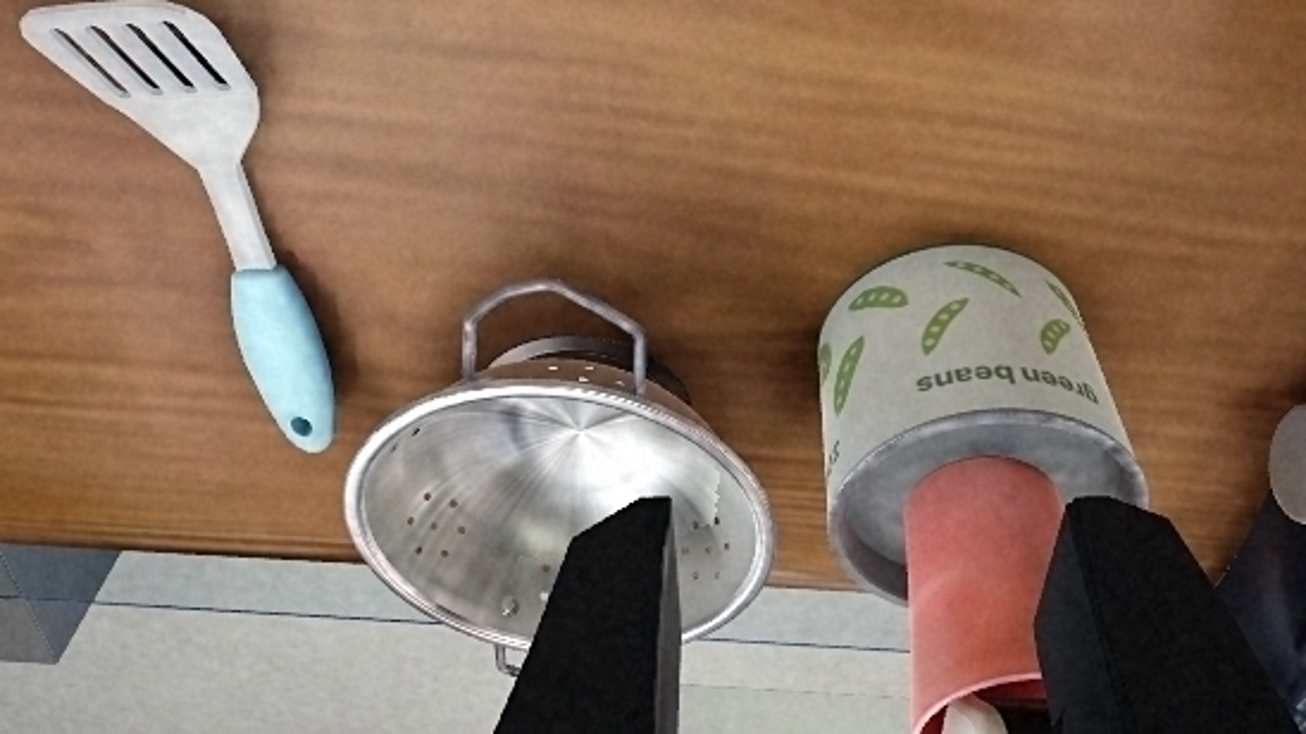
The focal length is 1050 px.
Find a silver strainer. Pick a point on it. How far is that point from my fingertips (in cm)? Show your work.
Where the fingertips would meet: at (867, 567), depth ≈ 11.9 cm
Silver strainer: at (570, 430), depth ≈ 26.7 cm
Ahead = object depth - fingertip depth = 26.7 - 11.9 = 14.8 cm
Right of the fingertips ≈ -6.1 cm
Down from the fingertips ≈ 0.9 cm
Straight-line distance = sqrt(ahead^2 + right^2 + down^2) = sqrt(14.8^2 + (-6.1)^2 + 0.9^2) = 16.0 cm
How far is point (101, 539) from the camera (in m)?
0.30
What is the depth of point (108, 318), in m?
0.25
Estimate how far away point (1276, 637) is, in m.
0.28
